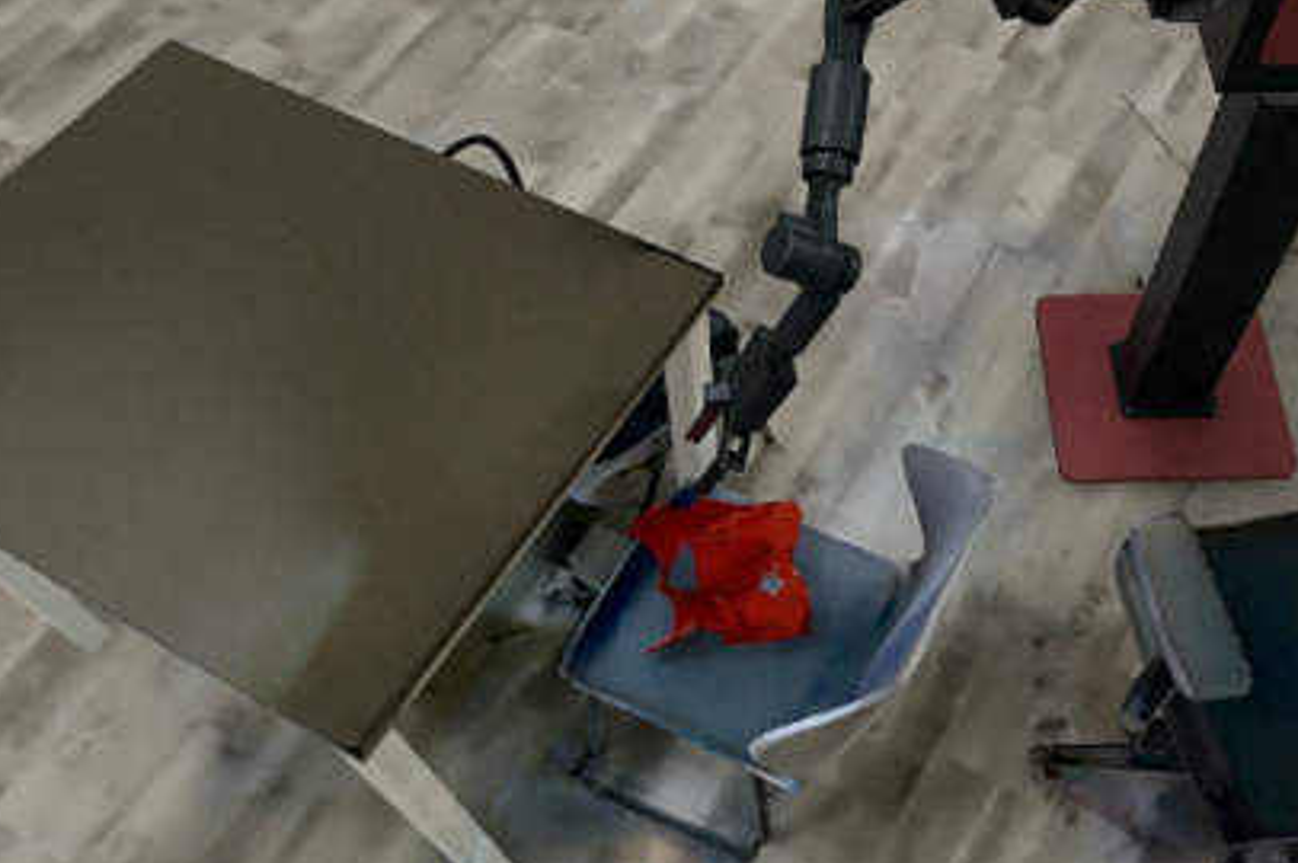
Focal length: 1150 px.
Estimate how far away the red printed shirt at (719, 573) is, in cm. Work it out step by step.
Real size ≈ 20.9 cm
Edge pixels: (712, 499), (727, 645)
Size in the image = sqrt((727 - 712)^2 + (645 - 499)^2) = 147 px
Distance = focal length * real size / size in the image = 1150 * 20.9 / 147 = 163.5 cm
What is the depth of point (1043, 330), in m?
2.438
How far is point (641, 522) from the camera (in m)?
1.670
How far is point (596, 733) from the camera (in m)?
1.918
